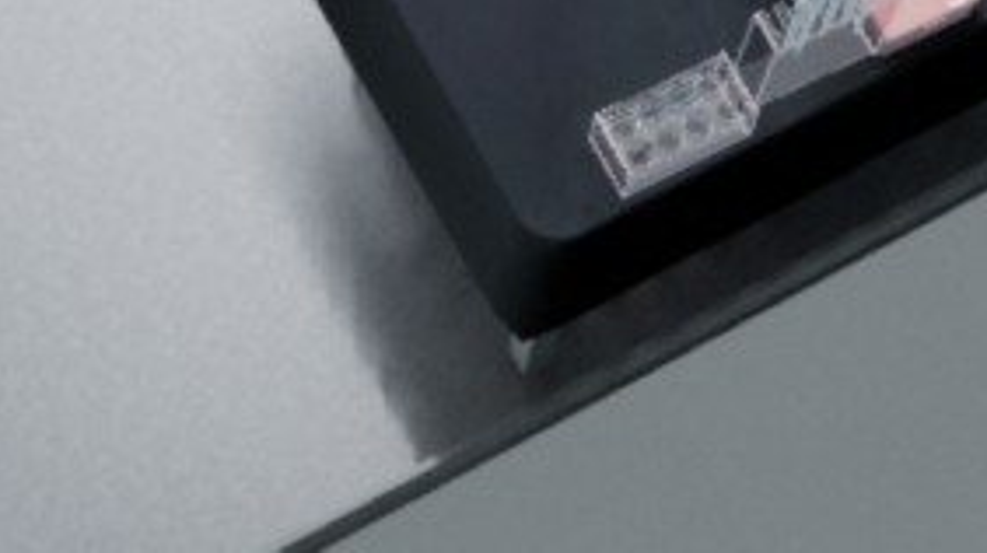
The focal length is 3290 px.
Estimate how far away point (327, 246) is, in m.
4.154
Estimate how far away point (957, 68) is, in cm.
366.8
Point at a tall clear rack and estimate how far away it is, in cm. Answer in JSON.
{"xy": [775, 75], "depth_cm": 349.4}
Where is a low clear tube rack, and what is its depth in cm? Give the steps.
Position in the image: (684, 134)
Opposite edges: (599, 160), (745, 87)
Size in the image = sqrt((745 - 599)**2 + (160 - 87)**2) = 163 px
Real size ~ 17.1 cm
Distance = focal length * real size / size in the image = 3290 * 17.1 / 163 = 345.1 cm
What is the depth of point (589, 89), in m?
3.482
